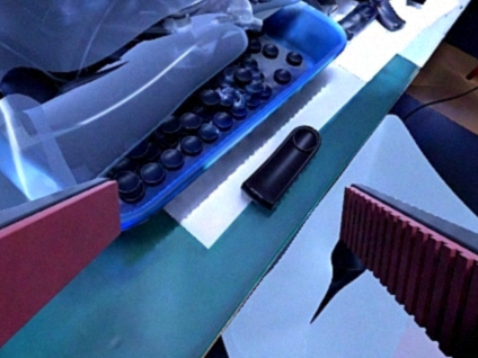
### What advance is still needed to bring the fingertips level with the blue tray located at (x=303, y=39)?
About 0.184 metres

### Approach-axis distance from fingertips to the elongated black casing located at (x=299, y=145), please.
About 0.098 metres

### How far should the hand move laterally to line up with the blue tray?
0.070 metres to the right

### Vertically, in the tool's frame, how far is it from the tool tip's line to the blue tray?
0.115 metres up

